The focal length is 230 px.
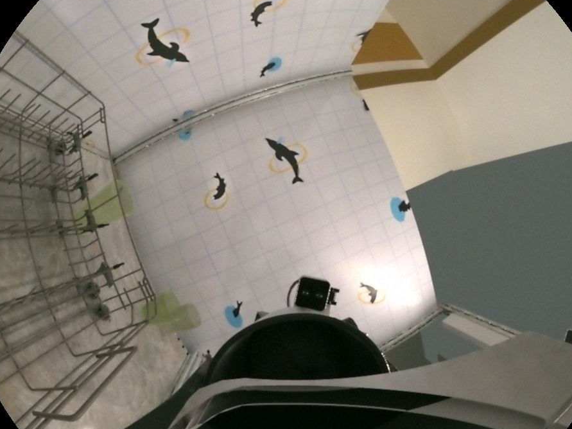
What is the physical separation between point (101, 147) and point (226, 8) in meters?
0.566

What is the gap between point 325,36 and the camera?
54.8 cm

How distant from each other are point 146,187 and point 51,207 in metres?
0.408

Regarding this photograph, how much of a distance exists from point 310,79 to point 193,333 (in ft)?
3.245

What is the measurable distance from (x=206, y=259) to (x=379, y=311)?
638 millimetres

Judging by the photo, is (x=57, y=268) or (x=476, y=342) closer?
(x=57, y=268)

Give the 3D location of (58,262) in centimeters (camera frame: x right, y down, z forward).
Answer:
(-43.1, 8.1, 28.7)

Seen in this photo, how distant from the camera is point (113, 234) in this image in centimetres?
52.0

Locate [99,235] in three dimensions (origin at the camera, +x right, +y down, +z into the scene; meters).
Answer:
(-0.466, 0.045, 0.457)

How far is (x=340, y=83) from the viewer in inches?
31.31

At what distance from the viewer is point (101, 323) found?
0.340 metres

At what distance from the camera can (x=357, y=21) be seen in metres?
0.501

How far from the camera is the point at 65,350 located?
0.214m

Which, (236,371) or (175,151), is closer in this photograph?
(236,371)

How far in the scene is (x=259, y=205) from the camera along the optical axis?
2.439 feet

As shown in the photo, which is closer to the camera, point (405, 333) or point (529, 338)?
point (529, 338)

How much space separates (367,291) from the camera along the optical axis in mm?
766
